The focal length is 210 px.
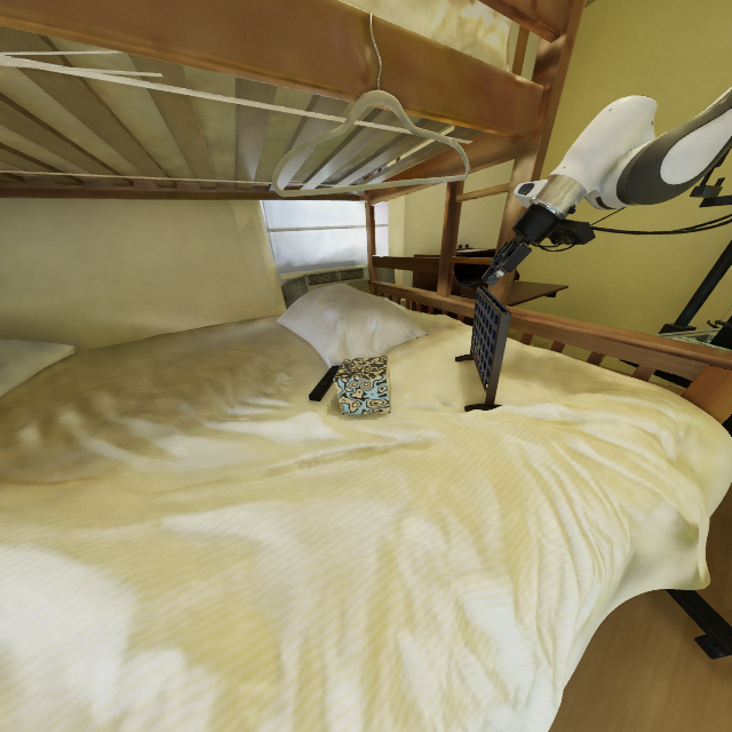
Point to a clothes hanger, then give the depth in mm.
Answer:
[372,97], 397 mm

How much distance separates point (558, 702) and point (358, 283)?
175.2 cm

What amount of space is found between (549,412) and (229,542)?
1.969ft

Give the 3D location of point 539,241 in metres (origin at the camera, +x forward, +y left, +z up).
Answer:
(0.502, -0.407, 0.291)

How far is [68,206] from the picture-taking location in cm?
91.7

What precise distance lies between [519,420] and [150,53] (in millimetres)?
779

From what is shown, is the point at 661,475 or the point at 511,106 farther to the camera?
the point at 511,106

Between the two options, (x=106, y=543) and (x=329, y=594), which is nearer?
(x=329, y=594)

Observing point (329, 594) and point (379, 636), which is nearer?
point (379, 636)

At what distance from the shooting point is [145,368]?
751 mm

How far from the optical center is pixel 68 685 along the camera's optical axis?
21.2 cm

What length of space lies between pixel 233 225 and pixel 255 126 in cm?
82.4

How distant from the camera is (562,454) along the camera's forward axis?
366mm

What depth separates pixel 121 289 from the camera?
1.094 meters

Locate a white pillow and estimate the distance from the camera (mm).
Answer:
[321, 310], 869 mm

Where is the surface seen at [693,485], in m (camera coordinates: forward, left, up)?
(0.381, -0.584, -0.213)

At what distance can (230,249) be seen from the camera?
4.065ft

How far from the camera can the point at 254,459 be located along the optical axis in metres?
0.434

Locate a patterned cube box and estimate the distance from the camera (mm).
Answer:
(364, 394), 519 mm

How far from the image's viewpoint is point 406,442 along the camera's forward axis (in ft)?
1.446
